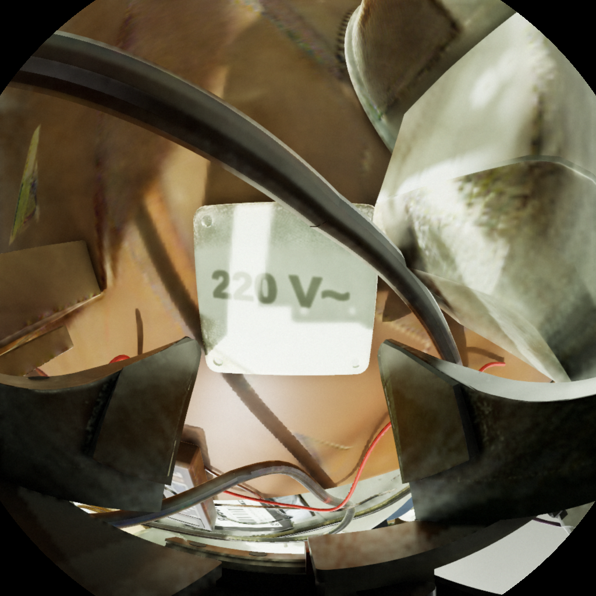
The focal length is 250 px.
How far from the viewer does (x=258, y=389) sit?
0.447 ft

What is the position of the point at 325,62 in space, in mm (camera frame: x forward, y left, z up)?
(89, -14, 125)

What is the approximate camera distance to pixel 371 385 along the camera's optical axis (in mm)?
136

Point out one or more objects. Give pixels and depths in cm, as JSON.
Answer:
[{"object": "thick black cables", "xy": [222, 128], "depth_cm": 2.8}]

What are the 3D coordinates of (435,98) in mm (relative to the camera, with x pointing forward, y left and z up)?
(47, -39, 57)

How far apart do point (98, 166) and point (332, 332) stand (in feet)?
0.548

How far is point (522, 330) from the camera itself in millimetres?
32

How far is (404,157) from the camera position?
0.210 ft

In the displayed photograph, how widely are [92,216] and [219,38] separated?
0.133 metres

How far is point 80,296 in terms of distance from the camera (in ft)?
0.336

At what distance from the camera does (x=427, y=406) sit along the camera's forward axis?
62 mm

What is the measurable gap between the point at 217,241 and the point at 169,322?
0.060 metres

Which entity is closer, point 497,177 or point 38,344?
point 497,177

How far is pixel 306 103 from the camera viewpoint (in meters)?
0.097

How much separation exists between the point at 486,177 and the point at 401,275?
1.56 inches

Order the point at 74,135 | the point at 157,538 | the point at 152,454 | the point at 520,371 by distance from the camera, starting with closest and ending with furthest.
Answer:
1. the point at 152,454
2. the point at 74,135
3. the point at 520,371
4. the point at 157,538

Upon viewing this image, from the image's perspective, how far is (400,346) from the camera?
91 mm

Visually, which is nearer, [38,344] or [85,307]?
[38,344]
